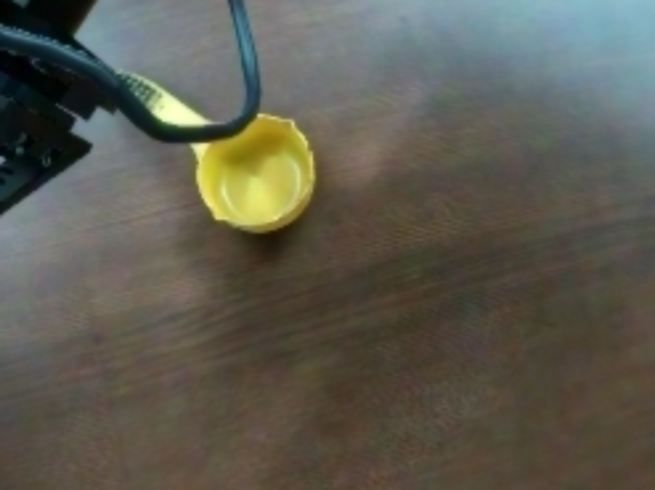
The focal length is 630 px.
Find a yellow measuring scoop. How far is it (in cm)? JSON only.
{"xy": [245, 168], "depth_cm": 37.3}
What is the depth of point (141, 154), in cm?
38.2
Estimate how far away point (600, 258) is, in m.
0.35
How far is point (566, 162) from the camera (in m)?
0.36
